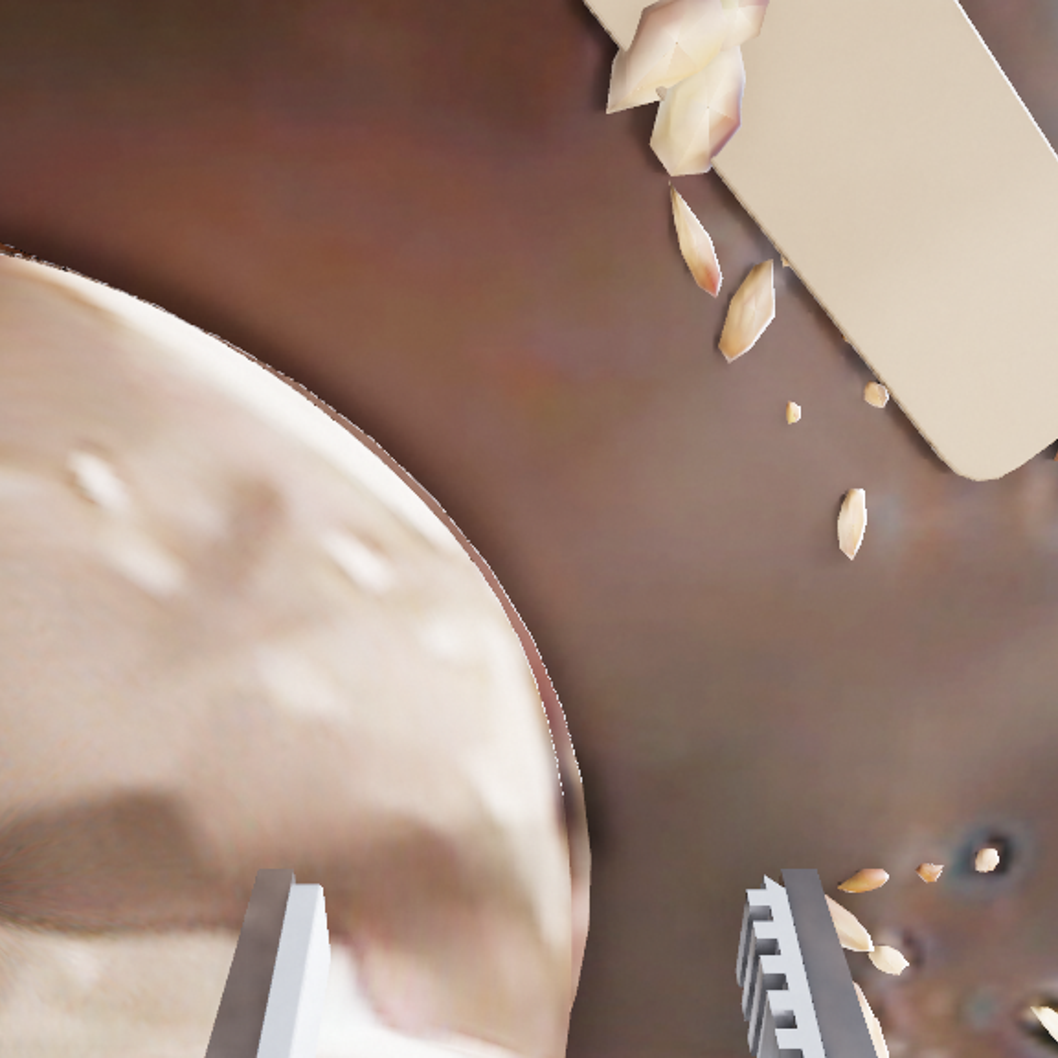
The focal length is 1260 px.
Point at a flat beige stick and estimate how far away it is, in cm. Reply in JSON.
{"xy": [889, 217], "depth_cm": 12.8}
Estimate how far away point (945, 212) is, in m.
0.128
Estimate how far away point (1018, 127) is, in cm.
12.6
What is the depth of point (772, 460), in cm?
13.8
